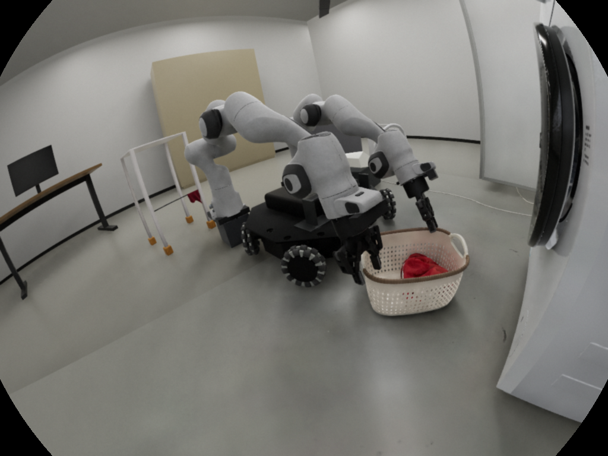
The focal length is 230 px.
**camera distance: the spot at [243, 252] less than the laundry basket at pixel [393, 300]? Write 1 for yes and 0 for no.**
0

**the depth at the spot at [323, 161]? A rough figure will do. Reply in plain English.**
Measured from the camera, the spot at [323, 161] is 0.43 m away.

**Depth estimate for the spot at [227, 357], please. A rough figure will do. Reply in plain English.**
The picture puts the spot at [227, 357] at a depth of 0.54 m.

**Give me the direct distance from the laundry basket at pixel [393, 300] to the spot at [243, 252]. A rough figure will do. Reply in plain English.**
The actual distance between the laundry basket at pixel [393, 300] and the spot at [243, 252] is close to 0.73 m.

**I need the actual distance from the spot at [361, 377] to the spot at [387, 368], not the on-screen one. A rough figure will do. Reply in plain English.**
A straight line from the spot at [361, 377] to the spot at [387, 368] would be 0.06 m long.

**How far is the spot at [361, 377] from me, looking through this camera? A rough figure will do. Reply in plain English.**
The z-distance from the camera to the spot at [361, 377] is 0.44 m.

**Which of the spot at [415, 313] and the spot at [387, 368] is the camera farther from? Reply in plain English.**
Of the spot at [415, 313] and the spot at [387, 368], the one sitting further away is the spot at [415, 313].

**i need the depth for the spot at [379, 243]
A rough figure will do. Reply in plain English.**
The spot at [379, 243] sits 0.54 m from the camera.

